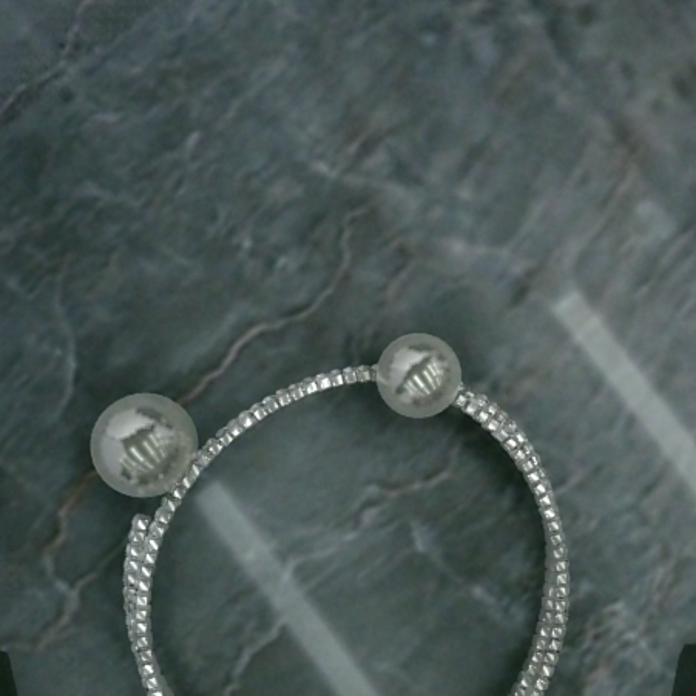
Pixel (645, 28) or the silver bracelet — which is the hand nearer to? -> the silver bracelet
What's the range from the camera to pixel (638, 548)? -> 0.13 metres
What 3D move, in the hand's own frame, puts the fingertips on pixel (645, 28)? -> 0.05 metres to the right / 0.07 metres up / 0.06 metres forward
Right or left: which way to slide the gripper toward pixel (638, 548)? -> right
